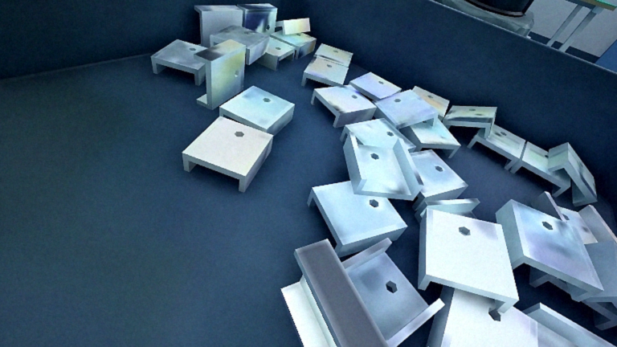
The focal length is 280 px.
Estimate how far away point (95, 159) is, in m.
0.062
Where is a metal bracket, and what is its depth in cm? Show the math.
Position in the image: (229, 80)
Edges: (219, 44), (223, 102)
Size in the image = sqrt((223 - 219)**2 + (102 - 44)**2) = 58 px
Physical size ~ 1.7 cm
Distance from the camera = focal length * physical size / size in the image = 280 * 1.7 / 58 = 8.2 cm
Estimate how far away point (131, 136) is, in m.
0.069
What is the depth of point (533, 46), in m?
0.093
